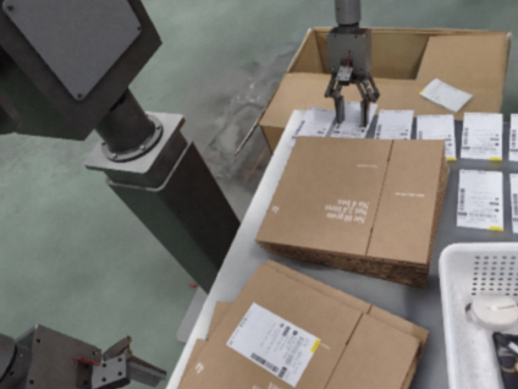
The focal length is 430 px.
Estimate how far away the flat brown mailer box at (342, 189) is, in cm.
80.1
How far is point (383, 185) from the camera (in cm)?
77.4
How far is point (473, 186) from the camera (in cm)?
82.2
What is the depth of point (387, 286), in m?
0.734
